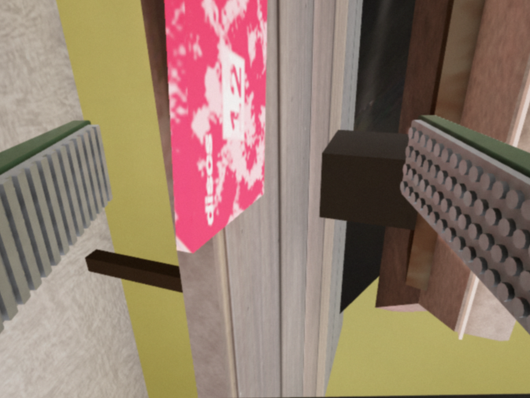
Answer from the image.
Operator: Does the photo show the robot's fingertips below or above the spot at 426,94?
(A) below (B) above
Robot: (A)
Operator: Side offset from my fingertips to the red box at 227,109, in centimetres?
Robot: Left: 1.1 centimetres.
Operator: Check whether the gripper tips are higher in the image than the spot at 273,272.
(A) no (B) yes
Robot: (B)
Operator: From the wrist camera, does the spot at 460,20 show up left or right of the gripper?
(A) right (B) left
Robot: (A)
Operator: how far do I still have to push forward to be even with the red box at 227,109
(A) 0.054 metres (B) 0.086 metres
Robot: (A)
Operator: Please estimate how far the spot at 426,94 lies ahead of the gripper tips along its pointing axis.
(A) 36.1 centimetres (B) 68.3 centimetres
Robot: (A)
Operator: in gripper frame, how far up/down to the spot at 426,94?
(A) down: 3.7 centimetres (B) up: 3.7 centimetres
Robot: (A)
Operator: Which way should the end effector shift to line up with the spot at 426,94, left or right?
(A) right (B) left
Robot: (A)
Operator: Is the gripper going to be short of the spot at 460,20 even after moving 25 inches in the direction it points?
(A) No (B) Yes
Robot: (A)
